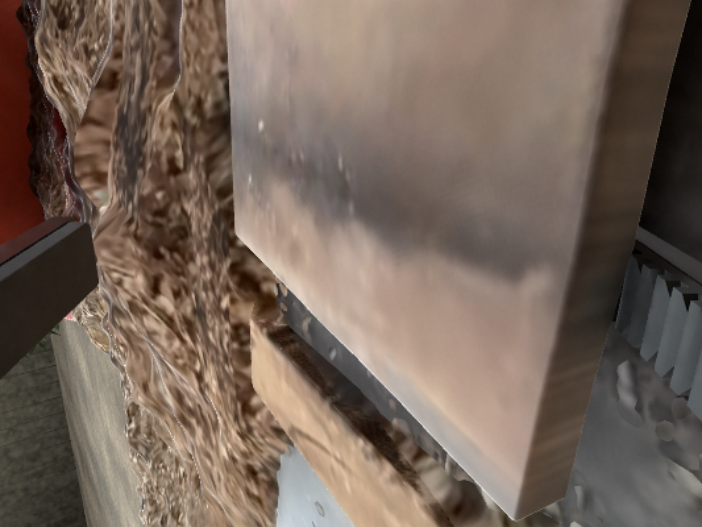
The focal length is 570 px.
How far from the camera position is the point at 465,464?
107 mm

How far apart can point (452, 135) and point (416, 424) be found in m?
0.10

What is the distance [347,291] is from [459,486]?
0.201 feet

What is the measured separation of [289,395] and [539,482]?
0.423 feet

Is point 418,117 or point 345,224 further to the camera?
point 345,224

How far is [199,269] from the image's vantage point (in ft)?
0.86

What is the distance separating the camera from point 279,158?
16.5 centimetres

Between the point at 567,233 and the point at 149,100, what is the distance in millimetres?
239

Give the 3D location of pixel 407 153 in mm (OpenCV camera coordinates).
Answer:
(11, -21, 108)

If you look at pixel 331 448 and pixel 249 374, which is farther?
pixel 249 374

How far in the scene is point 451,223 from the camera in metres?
0.10

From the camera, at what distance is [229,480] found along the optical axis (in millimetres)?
291

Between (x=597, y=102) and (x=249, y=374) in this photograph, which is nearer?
(x=597, y=102)

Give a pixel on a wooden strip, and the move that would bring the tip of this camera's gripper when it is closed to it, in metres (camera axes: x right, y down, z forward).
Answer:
[307,402], offset (-0.014, 0.050, 0.102)

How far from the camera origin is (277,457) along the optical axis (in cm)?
26.0

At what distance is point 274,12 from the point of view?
0.15 meters

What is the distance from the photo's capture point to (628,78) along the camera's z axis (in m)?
0.07

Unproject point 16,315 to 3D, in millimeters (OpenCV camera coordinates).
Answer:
(-44, 7, 75)
